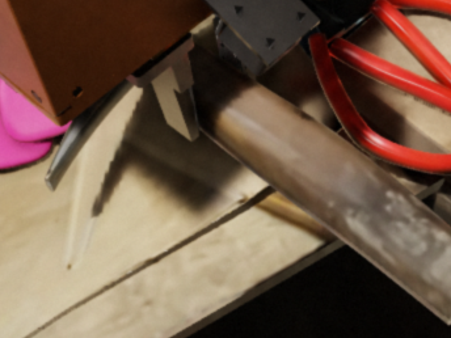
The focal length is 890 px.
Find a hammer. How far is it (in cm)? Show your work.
Pixel: (312, 176)
Endpoints: (304, 211), (355, 146)
Span in the image = sqrt((355 - 304)^2 + (211 - 146)^2) = 83 px
Physical span: about 3.4 cm
Distance = focal length * physical span / span in the image = 890 * 3.4 / 83 = 36.5 cm
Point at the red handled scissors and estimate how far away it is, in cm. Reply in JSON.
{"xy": [449, 96], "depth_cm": 42.2}
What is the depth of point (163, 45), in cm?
31.1
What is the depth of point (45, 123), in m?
0.42
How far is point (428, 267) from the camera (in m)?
0.33
